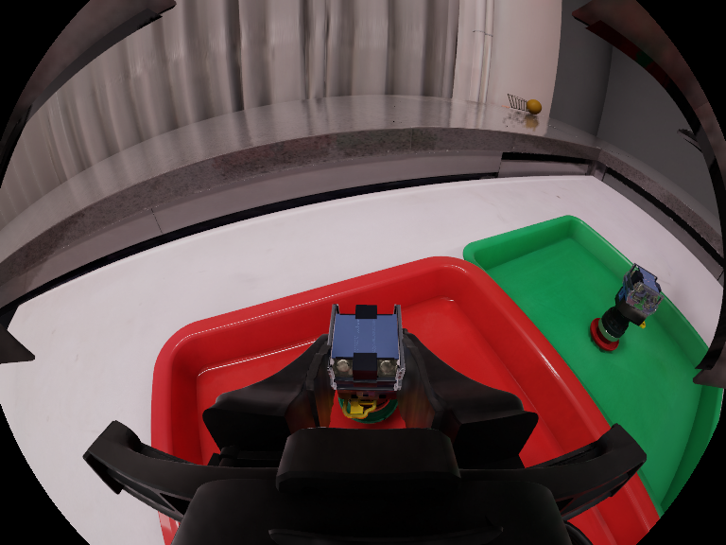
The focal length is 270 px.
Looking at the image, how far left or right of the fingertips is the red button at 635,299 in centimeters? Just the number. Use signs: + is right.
20.9
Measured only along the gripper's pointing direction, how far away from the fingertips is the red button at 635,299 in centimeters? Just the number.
1.2
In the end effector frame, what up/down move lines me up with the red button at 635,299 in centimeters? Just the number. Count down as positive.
-1.1
